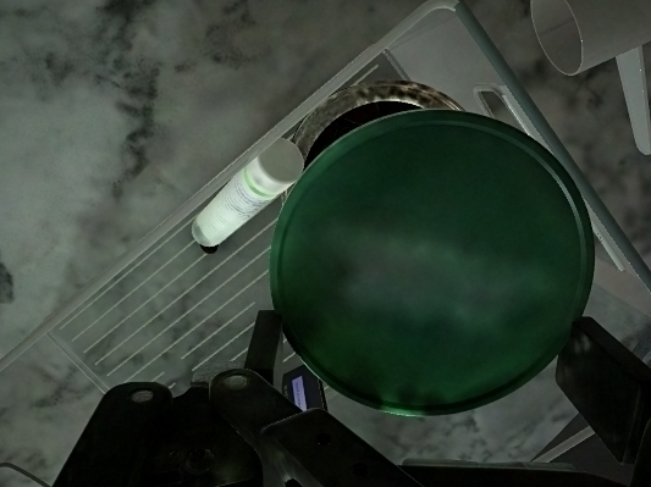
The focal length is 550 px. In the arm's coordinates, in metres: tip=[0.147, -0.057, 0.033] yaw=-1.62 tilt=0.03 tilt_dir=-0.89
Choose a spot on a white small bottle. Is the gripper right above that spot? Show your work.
White small bottle: at (229, 219)
Spot straight below the gripper: (379, 256)
Error right in the picture ≈ -0.067 m
Error up in the picture ≈ 0.014 m
Picture right, in the arm's axes = (cos(yaw), sin(yaw)) = (cos(-1.62), sin(-1.62)) = (-0.049, -0.999)
Picture up, in the arm's axes = (-sin(yaw), cos(yaw)) = (0.999, -0.049)
Move = error right · picture right + error up · picture up = -0.067 · (-0.049, -0.999) + 0.014 · (0.999, -0.049) = (0.017, 0.066) m
New position = tip + move = (0.147, -0.057) + (0.017, 0.066) = (0.164, 0.009) m
Distance to move = √(0.017² + 0.066²) = 0.068 m
Lined up (within 0.02 m)? 0.068 ≥ 0.02, so no
